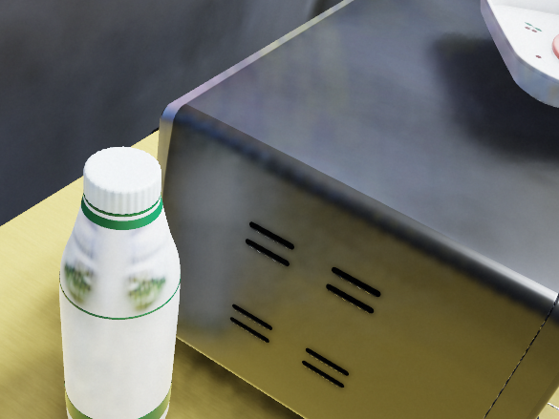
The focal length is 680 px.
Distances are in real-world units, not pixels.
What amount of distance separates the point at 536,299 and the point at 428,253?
0.167ft

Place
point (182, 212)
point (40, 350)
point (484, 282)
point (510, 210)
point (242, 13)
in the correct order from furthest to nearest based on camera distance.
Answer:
point (242, 13) > point (40, 350) > point (182, 212) > point (510, 210) > point (484, 282)

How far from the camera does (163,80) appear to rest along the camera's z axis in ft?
3.180

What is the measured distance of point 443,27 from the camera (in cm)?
50.3

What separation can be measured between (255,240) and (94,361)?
10.8 centimetres

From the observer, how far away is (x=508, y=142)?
1.290ft

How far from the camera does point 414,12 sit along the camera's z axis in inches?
20.23

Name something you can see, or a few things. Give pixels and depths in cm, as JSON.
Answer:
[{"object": "white square dish", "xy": [514, 24], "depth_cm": 45.0}, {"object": "white bottle", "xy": [134, 360], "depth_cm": 37.0}]

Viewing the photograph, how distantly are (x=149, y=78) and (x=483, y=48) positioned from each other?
21.70 inches

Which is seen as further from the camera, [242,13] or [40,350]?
[242,13]

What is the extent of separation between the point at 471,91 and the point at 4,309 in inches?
13.98

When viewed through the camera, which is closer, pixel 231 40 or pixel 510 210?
pixel 510 210

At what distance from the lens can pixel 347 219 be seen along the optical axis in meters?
0.332

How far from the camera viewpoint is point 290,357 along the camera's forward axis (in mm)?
402

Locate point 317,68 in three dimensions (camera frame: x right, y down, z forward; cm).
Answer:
(2.3, -8.7, 42.0)

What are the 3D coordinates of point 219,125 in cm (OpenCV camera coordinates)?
(-3.1, -4.4, 35.5)

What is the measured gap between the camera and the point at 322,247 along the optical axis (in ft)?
1.138

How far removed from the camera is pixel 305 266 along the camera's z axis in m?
0.359
